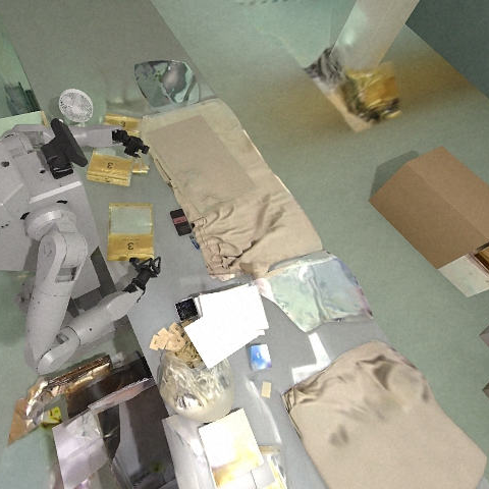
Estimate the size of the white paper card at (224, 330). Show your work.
True size: about 27.9 cm
Edges: (196, 348), (247, 317)
Size in pixels = sqrt((247 - 196)^2 + (348 - 317)^2) = 60 px
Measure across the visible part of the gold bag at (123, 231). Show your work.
True size: about 24.2 cm
Edges: (108, 231), (153, 231)
Size in pixels = 153 - 108 = 45 px
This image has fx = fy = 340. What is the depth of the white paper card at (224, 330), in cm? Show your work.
Depth = focal length * true size / size in pixels = 340 * 27.9 / 60 = 158.1 cm
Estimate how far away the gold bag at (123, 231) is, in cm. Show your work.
Depth = focal length * true size / size in pixels = 340 * 24.2 / 45 = 182.8 cm
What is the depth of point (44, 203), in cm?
103.6
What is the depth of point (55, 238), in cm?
101.0
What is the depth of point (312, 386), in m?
1.59
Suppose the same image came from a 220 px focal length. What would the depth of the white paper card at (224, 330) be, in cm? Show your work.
Depth = focal length * true size / size in pixels = 220 * 27.9 / 60 = 102.3 cm
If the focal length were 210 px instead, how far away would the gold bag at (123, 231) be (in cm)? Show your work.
Depth = focal length * true size / size in pixels = 210 * 24.2 / 45 = 112.9 cm
